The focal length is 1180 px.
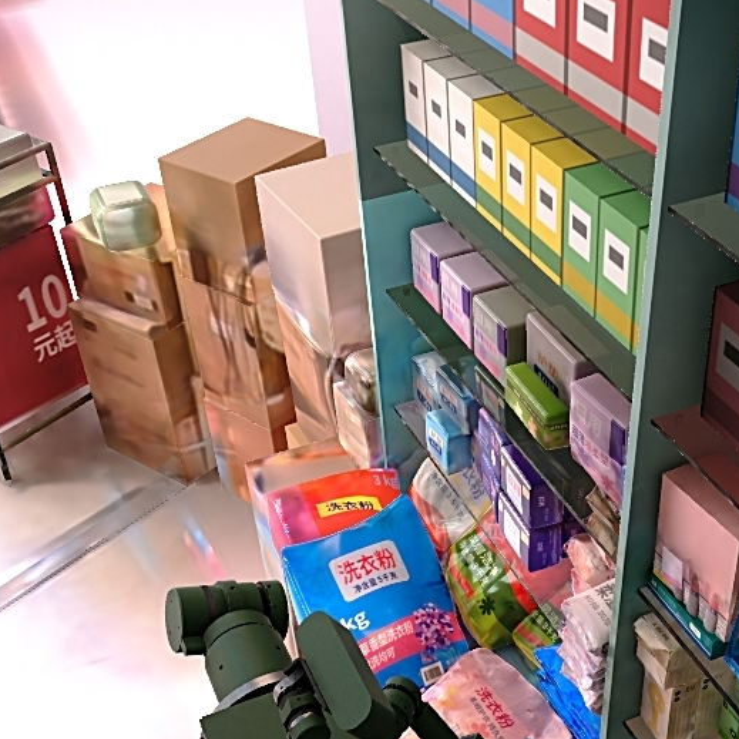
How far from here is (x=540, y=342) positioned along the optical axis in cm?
195.5

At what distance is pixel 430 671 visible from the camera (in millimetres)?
2142

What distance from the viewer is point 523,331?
79.54 inches

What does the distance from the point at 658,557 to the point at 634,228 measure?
446mm

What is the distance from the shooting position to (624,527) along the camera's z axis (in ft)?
5.145

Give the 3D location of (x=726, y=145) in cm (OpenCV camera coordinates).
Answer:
(39.2, -24.4, 130.1)

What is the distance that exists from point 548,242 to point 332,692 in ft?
2.864

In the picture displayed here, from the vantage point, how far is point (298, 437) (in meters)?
3.192

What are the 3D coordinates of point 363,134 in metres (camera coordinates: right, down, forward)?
(-0.007, -0.428, 2.234)

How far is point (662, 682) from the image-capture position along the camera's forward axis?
1.644 meters

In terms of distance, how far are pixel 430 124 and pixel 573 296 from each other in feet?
1.722

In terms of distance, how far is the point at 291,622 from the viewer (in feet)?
9.147

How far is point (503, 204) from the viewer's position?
1892mm

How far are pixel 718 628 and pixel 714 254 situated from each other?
48.9 cm

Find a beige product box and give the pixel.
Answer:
[665, 722]

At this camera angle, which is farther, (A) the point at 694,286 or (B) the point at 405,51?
(B) the point at 405,51

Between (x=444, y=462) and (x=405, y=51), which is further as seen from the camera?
(x=444, y=462)
